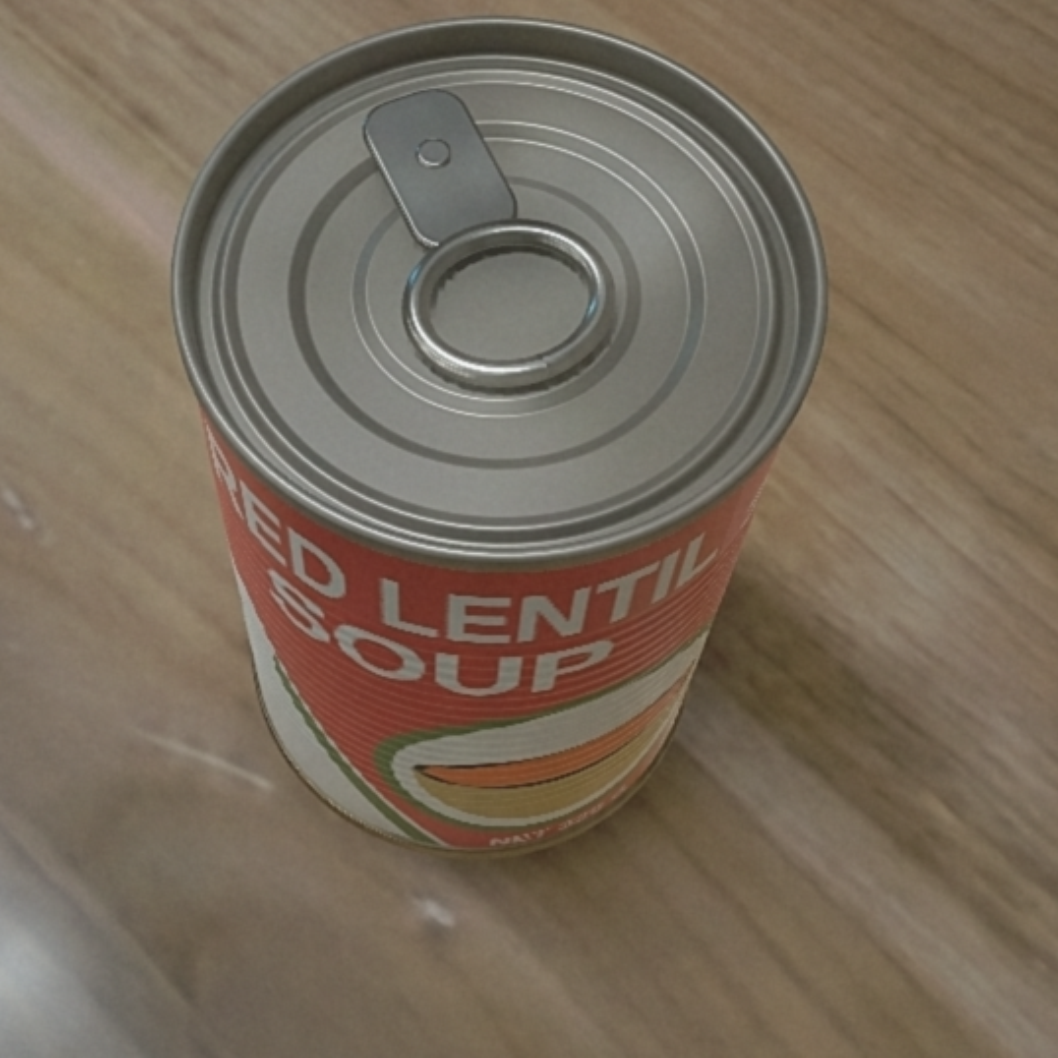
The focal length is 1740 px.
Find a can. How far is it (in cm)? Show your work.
Pixel: (563, 223)
Edge pixels: (171, 310), (746, 534)
Size in pixels = √((746 - 171)² + (534 - 310)²) = 617 px
Actual size ≈ 6.4 cm
Depth = focal length · actual size / size in pixels = 1740 · 6.4 / 617 = 18.0 cm
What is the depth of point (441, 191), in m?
0.185
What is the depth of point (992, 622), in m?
0.269
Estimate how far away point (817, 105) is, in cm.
31.6
